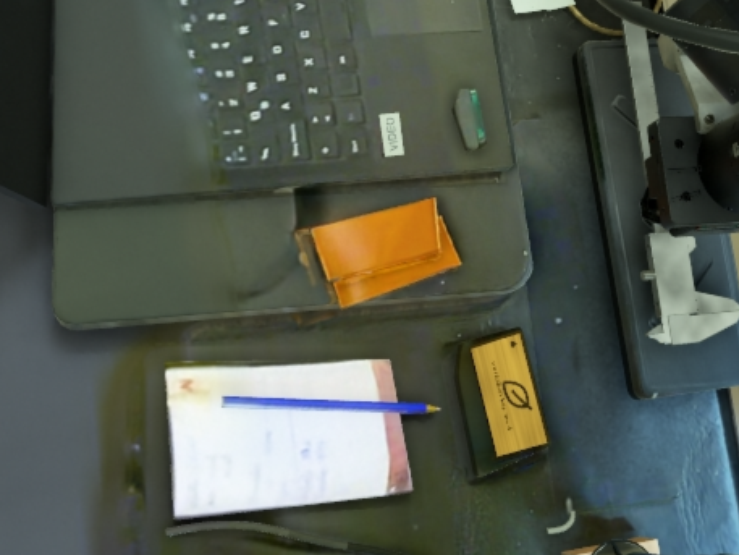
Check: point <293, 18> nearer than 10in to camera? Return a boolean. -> false
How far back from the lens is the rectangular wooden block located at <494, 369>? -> 27.8in
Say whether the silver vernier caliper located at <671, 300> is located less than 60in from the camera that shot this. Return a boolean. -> true
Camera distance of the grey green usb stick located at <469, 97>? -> 27.6in
